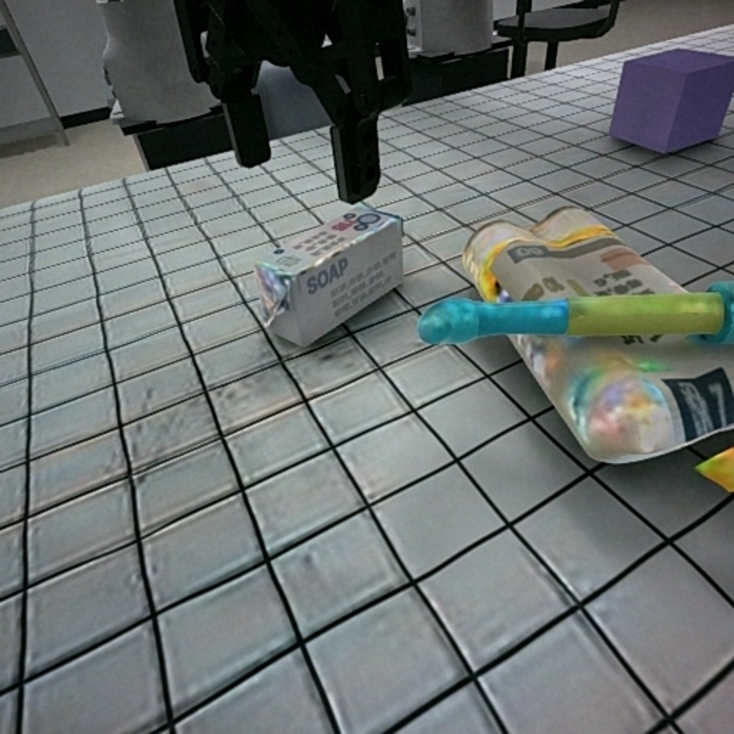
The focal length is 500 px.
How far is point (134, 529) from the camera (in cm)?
22.0
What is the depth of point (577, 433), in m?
0.21
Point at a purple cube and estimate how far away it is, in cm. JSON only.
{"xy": [678, 96], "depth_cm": 43.2}
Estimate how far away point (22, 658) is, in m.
0.18
